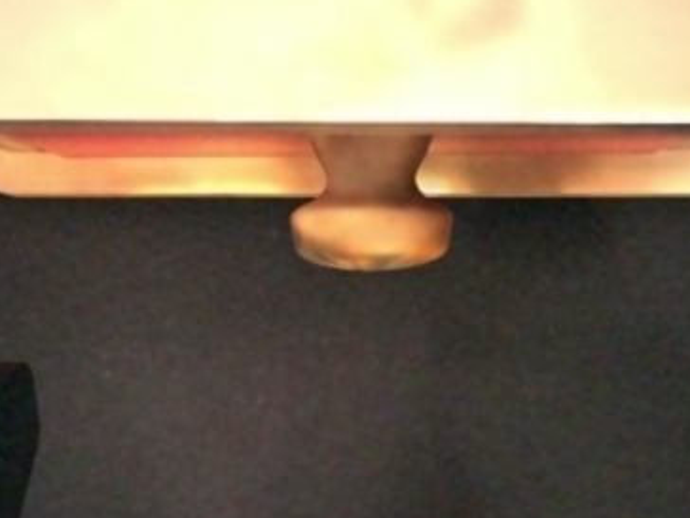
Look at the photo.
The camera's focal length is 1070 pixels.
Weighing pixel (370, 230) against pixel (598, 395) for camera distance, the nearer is pixel (370, 230).
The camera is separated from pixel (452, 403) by 0.22 m.
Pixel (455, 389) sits 0.22 m from the camera.
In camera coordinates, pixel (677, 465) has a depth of 0.22 m.
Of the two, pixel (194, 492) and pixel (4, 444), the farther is pixel (194, 492).
